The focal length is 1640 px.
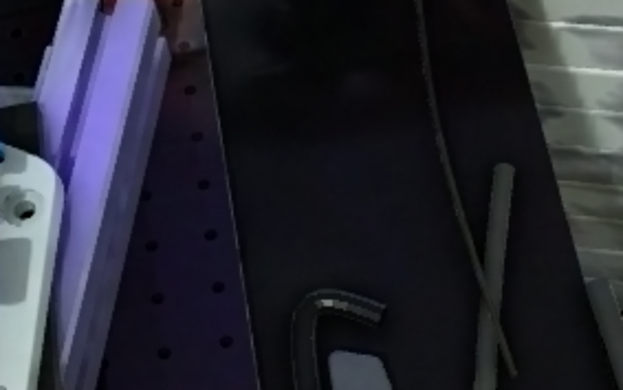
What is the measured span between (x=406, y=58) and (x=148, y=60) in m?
0.119

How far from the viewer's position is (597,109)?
106.7 centimetres

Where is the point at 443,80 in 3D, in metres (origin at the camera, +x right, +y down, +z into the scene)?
(0.059, -0.051, 0.728)

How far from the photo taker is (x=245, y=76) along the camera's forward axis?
741 millimetres

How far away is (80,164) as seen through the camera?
65.5 cm

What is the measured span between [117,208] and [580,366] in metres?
0.198

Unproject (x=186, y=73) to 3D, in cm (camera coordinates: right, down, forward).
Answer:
(-5.6, -5.4, 73.0)

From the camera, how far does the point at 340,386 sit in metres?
0.638

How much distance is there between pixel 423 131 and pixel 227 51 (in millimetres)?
101

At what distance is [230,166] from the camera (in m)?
0.716

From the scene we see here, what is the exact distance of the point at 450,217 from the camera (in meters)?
0.690

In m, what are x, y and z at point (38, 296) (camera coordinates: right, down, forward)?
(-0.101, 0.037, 0.602)

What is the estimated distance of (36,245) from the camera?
613 mm

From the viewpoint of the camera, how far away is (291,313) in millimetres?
674

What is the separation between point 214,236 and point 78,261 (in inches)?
3.06

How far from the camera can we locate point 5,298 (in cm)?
60.2

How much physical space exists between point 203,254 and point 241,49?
0.379ft
